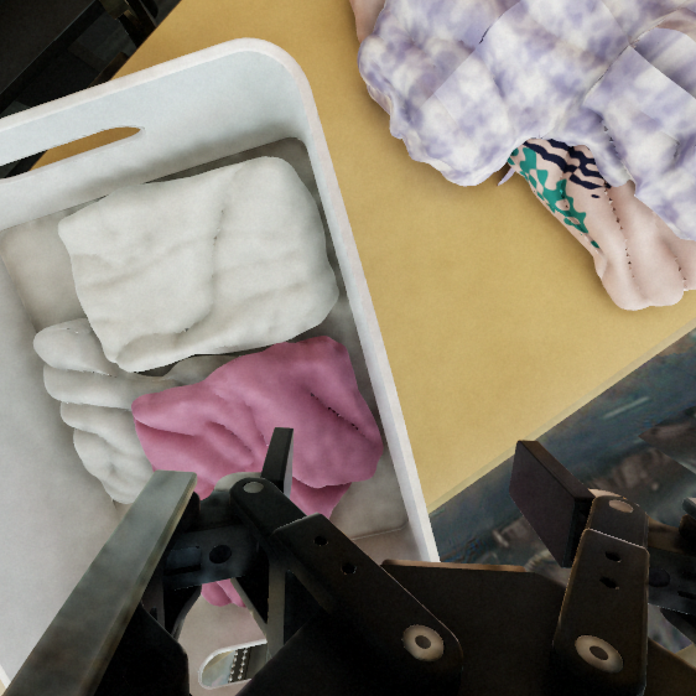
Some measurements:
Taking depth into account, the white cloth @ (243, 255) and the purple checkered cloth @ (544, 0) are 23.6 cm apart.
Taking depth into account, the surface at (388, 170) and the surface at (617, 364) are 25.6 cm apart.
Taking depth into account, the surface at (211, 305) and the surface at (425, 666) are 28.7 cm apart.
